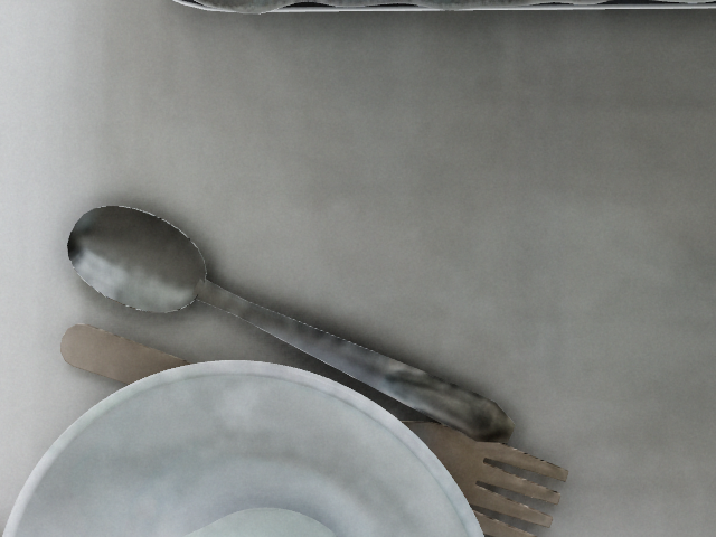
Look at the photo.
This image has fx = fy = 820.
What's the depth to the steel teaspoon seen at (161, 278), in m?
Maybe 0.251 m.

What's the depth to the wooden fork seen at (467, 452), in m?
Maybe 0.238 m.

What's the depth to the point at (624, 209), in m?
Maybe 0.236 m.

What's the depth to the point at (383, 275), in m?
Maybe 0.245 m.

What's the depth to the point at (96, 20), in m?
Maybe 0.257 m.

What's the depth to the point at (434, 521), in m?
Maybe 0.217 m.

